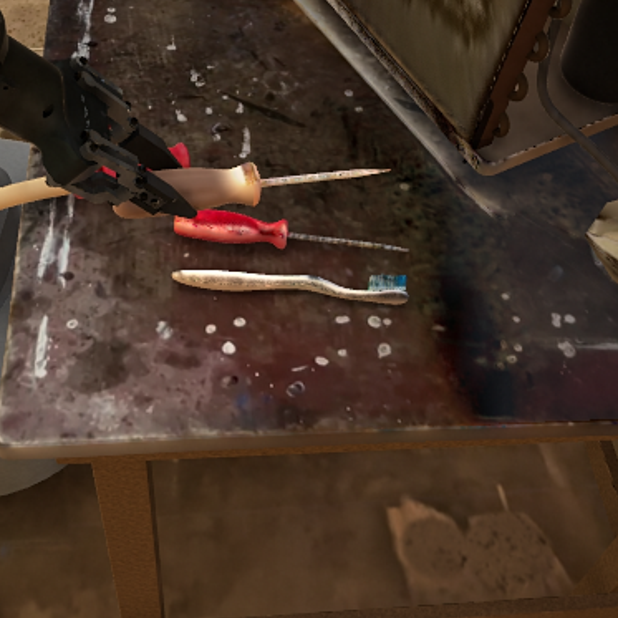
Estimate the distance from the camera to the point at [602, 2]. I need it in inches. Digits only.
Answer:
30.4
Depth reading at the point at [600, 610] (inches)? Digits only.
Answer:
44.8
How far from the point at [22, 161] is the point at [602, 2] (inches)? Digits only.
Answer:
37.4
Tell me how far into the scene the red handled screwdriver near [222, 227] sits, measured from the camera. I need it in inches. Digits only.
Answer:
28.8
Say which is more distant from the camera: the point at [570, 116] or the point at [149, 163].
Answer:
point at [570, 116]
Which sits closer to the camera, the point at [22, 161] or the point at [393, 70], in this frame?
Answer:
point at [393, 70]
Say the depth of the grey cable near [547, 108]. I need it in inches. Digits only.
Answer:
30.9
